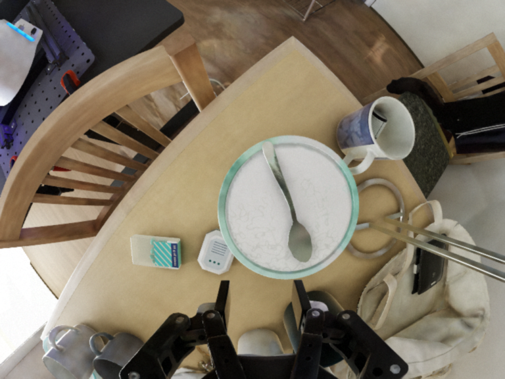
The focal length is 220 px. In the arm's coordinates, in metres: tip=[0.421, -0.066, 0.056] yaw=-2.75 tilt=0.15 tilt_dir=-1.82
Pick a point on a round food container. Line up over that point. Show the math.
Round food container: at (255, 147)
Going straight down, the gripper lands at: (253, 257)
Offset right in the image ~ 0.002 m
Offset up in the image ~ 0.118 m
Image right, in the arm's axes = (cos(yaw), sin(yaw)) = (cos(-2.75), sin(-2.75)) = (-0.924, -0.382)
Image up, in the arm's axes = (-sin(yaw), cos(yaw)) = (0.382, -0.924)
Move = offset right * image right + offset up * image up = 0.002 * (-0.924, -0.382) + 0.118 * (0.382, -0.924) = (0.043, -0.110) m
New position = tip + move = (0.421, -0.066) + (0.043, -0.110) = (0.464, -0.176) m
Length of the move = sqrt(0.043**2 + (-0.110)**2) = 0.118 m
Already lined up (within 0.02 m)? 0.118 >= 0.02, so no
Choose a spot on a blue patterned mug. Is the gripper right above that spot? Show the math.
Blue patterned mug: at (398, 147)
Going straight down, the gripper lands at: (253, 257)
Offset right in the image ~ 0.193 m
Offset up in the image ~ 0.130 m
Image right, in the arm's axes = (cos(yaw), sin(yaw)) = (cos(-2.75), sin(-2.75)) = (-0.924, -0.382)
Image up, in the arm's axes = (-sin(yaw), cos(yaw)) = (0.382, -0.924)
Move = offset right * image right + offset up * image up = 0.193 * (-0.924, -0.382) + 0.130 * (0.382, -0.924) = (-0.129, -0.194) m
New position = tip + move = (0.421, -0.066) + (-0.129, -0.194) = (0.292, -0.260) m
Length of the move = sqrt((-0.129)**2 + (-0.194)**2) = 0.233 m
Lined up (within 0.02 m)? 0.233 >= 0.02, so no
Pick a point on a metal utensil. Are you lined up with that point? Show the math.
Metal utensil: at (303, 250)
Going straight down, the gripper lands at: (253, 257)
Offset right in the image ~ 0.056 m
Offset up in the image ~ 0.007 m
Image right, in the arm's axes = (cos(yaw), sin(yaw)) = (cos(-2.75), sin(-2.75)) = (-0.924, -0.382)
Image up, in the arm's axes = (-sin(yaw), cos(yaw)) = (0.382, -0.924)
Move = offset right * image right + offset up * image up = 0.056 * (-0.924, -0.382) + 0.007 * (0.382, -0.924) = (-0.049, -0.028) m
New position = tip + move = (0.421, -0.066) + (-0.049, -0.028) = (0.372, -0.094) m
Length of the move = sqrt((-0.049)**2 + (-0.028)**2) = 0.056 m
Lined up (within 0.02 m)? 0.056 >= 0.02, so no
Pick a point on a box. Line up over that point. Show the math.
Box: at (160, 254)
Going straight down, the gripper lands at: (253, 257)
Offset right in the image ~ -0.123 m
Offset up in the image ~ -0.020 m
Image right, in the arm's axes = (cos(yaw), sin(yaw)) = (cos(-2.75), sin(-2.75)) = (-0.924, -0.382)
Image up, in the arm's axes = (-sin(yaw), cos(yaw)) = (0.382, -0.924)
Move = offset right * image right + offset up * image up = -0.123 * (-0.924, -0.382) + (-0.020) * (0.382, -0.924) = (0.106, 0.065) m
New position = tip + move = (0.421, -0.066) + (0.106, 0.065) = (0.527, -0.001) m
Length of the move = sqrt(0.106**2 + 0.065**2) = 0.124 m
Already lined up (within 0.02 m)? 0.124 >= 0.02, so no
